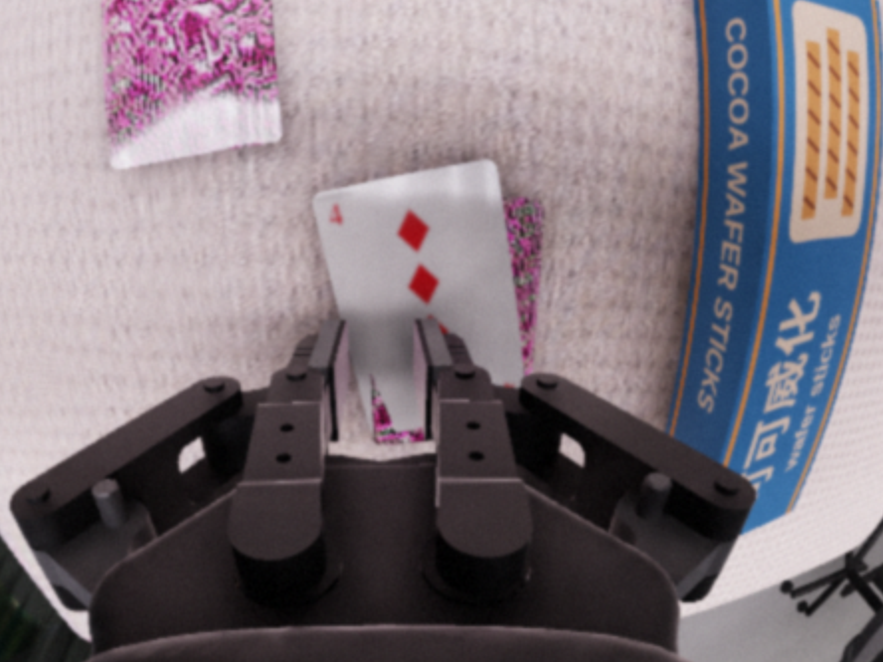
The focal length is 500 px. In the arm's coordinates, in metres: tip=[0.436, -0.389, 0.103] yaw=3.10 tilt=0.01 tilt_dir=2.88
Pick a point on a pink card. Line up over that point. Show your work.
Pink card: pixel (170, 80)
Where the gripper would land: (380, 341)
Error right in the image ≈ -0.065 m
Error up in the image ≈ 0.087 m
Image right, in the arm's axes = (cos(yaw), sin(yaw)) = (cos(3.10), sin(3.10)) = (-0.999, 0.042)
Image up, in the arm's axes = (-sin(yaw), cos(yaw)) = (-0.042, -0.999)
Move = error right × image right + error up × image up = -0.065 × (-0.999, 0.042) + 0.087 × (-0.042, -0.999) = (0.061, -0.090) m
New position = tip + move = (0.436, -0.389) + (0.061, -0.090) = (0.497, -0.479) m
Length of the move = √(0.061² + (-0.090)²) = 0.109 m
Already lined up (within 0.02 m)? 0.109 ≥ 0.02, so no
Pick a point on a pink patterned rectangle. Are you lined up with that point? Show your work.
Pink patterned rectangle: pixel (529, 223)
Where the gripper would land: (380, 341)
Error right in the image ≈ 0.048 m
Error up in the image ≈ 0.039 m
Image right, in the arm's axes = (cos(yaw), sin(yaw)) = (cos(3.10), sin(3.10)) = (-0.999, 0.042)
Image up, in the arm's axes = (-sin(yaw), cos(yaw)) = (-0.042, -0.999)
Move = error right × image right + error up × image up = 0.048 × (-0.999, 0.042) + 0.039 × (-0.042, -0.999) = (-0.050, -0.037) m
New position = tip + move = (0.436, -0.389) + (-0.050, -0.037) = (0.386, -0.426) m
Length of the move = √((-0.050)² + (-0.037)²) = 0.062 m
Lined up (within 0.02 m)? 0.062 ≥ 0.02, so no
